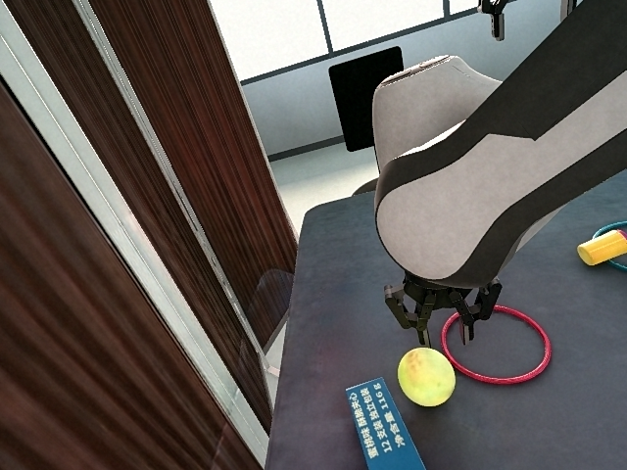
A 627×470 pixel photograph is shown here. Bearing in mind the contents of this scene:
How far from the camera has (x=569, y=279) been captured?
53.3 centimetres

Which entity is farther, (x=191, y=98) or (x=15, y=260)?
(x=191, y=98)

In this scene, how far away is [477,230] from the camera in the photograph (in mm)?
188

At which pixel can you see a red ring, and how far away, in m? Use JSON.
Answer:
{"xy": [476, 377], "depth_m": 0.440}

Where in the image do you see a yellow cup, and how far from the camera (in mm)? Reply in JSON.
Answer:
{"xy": [594, 256], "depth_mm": 524}

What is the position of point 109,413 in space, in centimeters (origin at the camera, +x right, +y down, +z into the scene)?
(-33.4, 29.2, 57.5)

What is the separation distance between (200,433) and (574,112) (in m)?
0.856

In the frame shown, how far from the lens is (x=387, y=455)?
1.165 ft

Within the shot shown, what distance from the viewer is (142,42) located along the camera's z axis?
3.232 ft

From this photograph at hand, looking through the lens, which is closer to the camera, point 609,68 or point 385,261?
point 609,68

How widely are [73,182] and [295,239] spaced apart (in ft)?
3.966

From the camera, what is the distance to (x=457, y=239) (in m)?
0.197

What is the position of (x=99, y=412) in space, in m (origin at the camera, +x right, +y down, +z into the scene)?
(-0.342, 0.284, 0.562)

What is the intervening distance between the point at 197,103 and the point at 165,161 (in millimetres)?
259

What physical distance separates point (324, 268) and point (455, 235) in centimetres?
54.1

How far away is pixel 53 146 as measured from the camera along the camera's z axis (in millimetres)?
514

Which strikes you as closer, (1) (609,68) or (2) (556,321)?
(1) (609,68)

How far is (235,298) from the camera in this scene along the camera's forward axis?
1302 millimetres

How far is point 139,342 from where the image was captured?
0.635 meters
